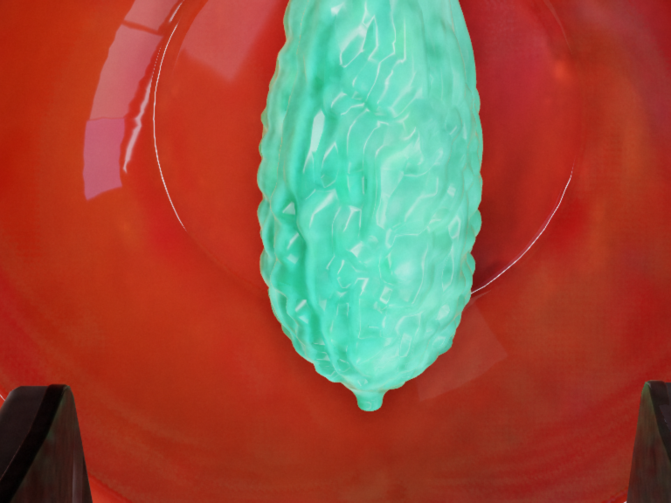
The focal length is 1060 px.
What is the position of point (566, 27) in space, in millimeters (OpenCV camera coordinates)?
(46, -44, 209)

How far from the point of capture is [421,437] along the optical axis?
22.6 centimetres

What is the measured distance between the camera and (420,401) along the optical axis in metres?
0.231

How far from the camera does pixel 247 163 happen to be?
224 millimetres

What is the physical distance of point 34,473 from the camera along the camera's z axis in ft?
0.345

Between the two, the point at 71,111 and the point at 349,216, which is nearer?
the point at 349,216

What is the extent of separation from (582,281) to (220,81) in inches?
3.39

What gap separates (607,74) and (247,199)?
7.9cm

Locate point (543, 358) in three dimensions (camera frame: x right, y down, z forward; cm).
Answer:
(4.4, 2.3, 22.4)

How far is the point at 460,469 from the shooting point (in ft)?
0.718

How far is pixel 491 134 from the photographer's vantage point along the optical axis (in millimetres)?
220

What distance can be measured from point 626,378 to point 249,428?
7.8cm

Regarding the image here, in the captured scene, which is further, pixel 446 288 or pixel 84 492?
pixel 446 288

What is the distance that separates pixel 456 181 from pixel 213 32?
6.2 cm

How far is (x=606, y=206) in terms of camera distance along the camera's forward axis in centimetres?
21.9

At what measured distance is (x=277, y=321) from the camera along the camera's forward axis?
0.776 ft

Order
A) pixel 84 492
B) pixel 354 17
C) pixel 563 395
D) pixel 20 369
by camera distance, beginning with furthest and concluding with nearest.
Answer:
pixel 563 395
pixel 20 369
pixel 354 17
pixel 84 492

